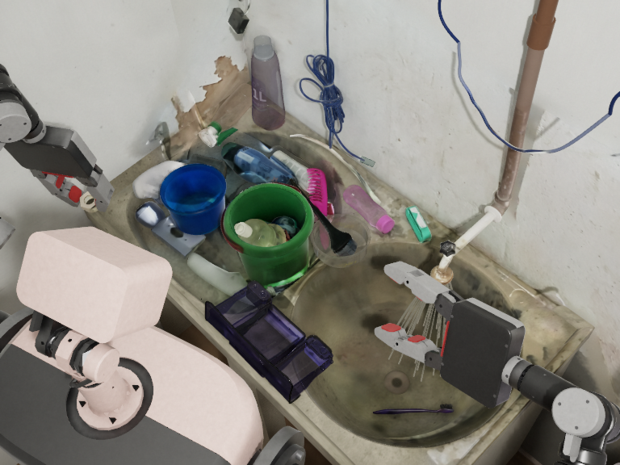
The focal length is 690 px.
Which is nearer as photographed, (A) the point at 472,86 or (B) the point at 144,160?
(A) the point at 472,86

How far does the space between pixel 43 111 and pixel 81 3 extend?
244mm

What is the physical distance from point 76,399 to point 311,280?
0.91m

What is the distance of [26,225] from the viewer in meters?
1.64

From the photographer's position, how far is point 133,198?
1767 millimetres

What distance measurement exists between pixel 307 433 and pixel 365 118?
73.2cm

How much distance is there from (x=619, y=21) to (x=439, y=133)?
0.51m

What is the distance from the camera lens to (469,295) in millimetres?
1636

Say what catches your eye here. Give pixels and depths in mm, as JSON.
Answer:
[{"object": "purple toothbrush", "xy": [445, 409], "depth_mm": 1584}, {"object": "blue coiled cable", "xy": [330, 74], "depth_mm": 1583}, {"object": "blue plastic basin", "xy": [191, 211], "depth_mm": 1766}, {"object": "blue hanging cable", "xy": [511, 146], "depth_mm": 1155}, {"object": "dark purple plastic tray", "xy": [279, 360], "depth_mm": 1440}]

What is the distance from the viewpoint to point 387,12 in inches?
52.98

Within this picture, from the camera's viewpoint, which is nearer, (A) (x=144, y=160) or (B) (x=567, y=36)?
(B) (x=567, y=36)

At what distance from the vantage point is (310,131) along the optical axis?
6.093 feet

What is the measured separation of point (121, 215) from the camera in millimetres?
1722

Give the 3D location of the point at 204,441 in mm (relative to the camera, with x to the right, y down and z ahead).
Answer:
(-105, 208, 688)

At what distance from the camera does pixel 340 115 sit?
164.8cm

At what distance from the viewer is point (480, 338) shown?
1077mm

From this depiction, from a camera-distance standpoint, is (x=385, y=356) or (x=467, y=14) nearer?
(x=467, y=14)

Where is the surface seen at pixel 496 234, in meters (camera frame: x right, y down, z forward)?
(0.413, 0.004, 1.525)
